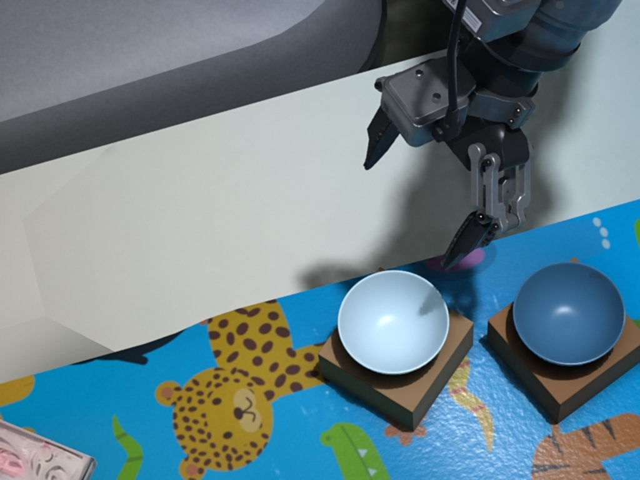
<question>The surface at (361,99): how much farther than the surface at (256,424)?</question>
<answer>Around 1.2 feet</answer>
<question>Can you measure the surface at (179,347) to the surface at (438,470)?</question>
<answer>Around 0.7 feet</answer>
<question>Tell me which of the surface at (32,330) and the surface at (438,470) sits nearer to the lens.</question>
<answer>The surface at (438,470)</answer>
<question>Along the viewing direction, how far away is the surface at (179,347)?</question>
<answer>Around 4.5 feet</answer>
<question>Which of these is closer to the viewer: the surface at (271,459) or the surface at (243,33)?</question>
<answer>The surface at (271,459)</answer>
